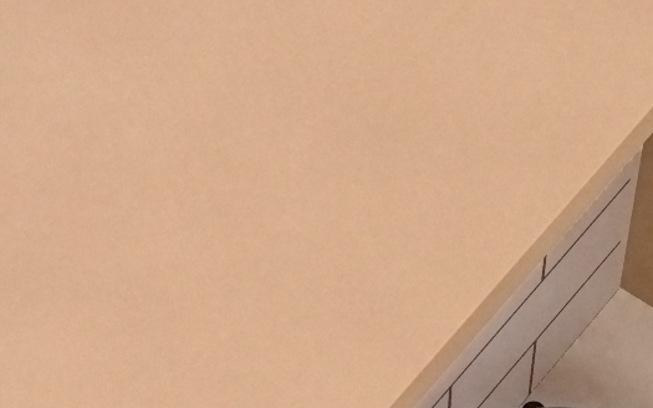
Q1. Looking at this photo, what's the depth of the spot at (300, 210)?
Options: 38 centimetres | 24 centimetres
A1. 38 centimetres

Q2. Next, the distance between the spot at (72, 8) and the spot at (433, 347).
Options: 9 centimetres | 39 centimetres | 18 centimetres
A2. 9 centimetres

Q3. Now find how far the spot at (137, 356) is from the spot at (274, 367). I need it in cm.
A3. 2 centimetres.

Q4. Where along the depth axis is the spot at (72, 8), counting from the camera?
Options: 41 centimetres | 21 centimetres
A4. 41 centimetres

Q5. How far does the camera sit from the spot at (274, 367)?
Options: 76 centimetres | 37 centimetres
A5. 37 centimetres

